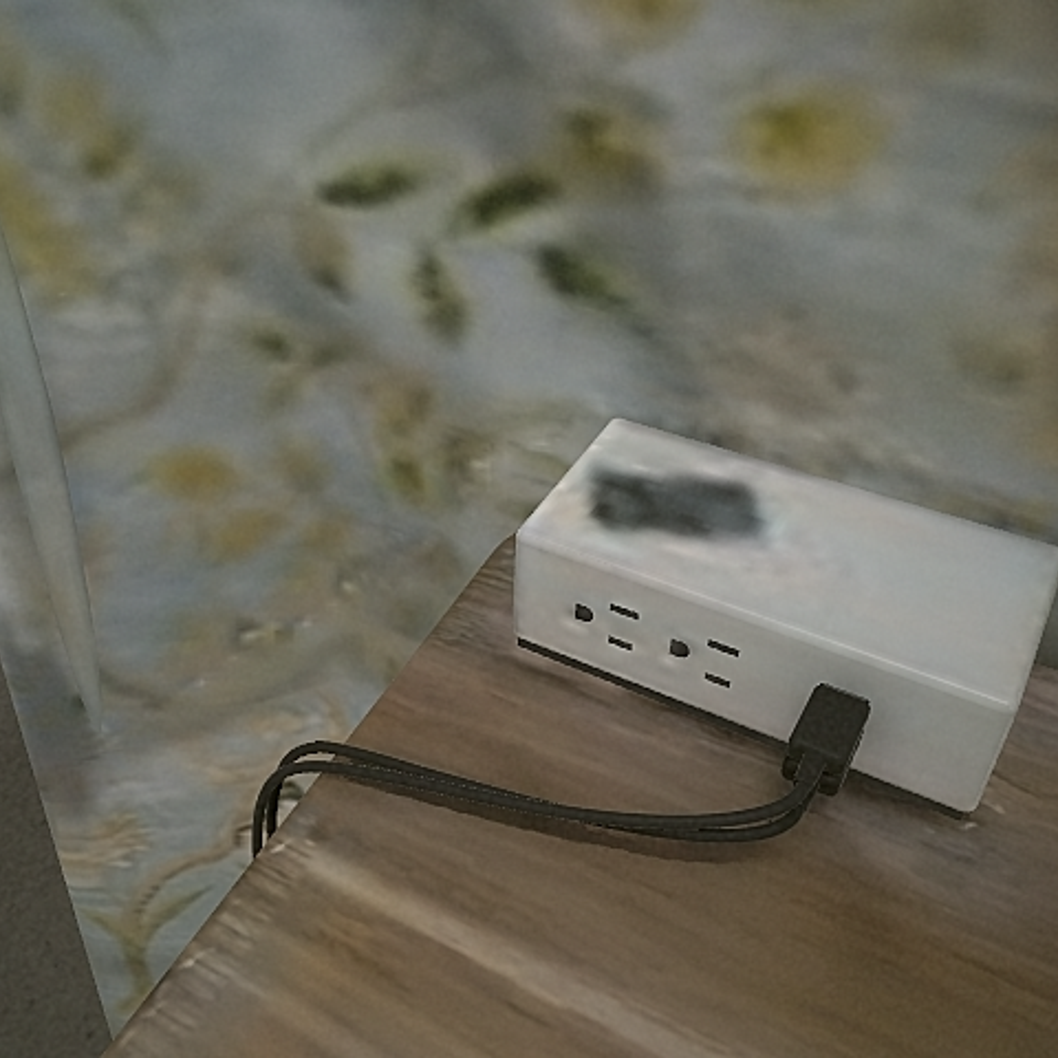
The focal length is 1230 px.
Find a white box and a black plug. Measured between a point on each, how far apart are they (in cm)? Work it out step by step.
White box: at (787, 591), depth ~ 33.9 cm
Black plug: at (825, 746), depth ~ 31.3 cm
Difference in the image plane ~ 3.8 cm
Depth difference = 33.9 - 31.3 = 2.6 cm
Straight-line distance = sqrt(difference in the image plane**2 + depth difference**2) = sqrt(3.8**2 + 2.6**2) = 4.6 cm
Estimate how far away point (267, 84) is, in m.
0.39
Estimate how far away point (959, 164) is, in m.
0.28
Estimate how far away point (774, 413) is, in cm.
38.4
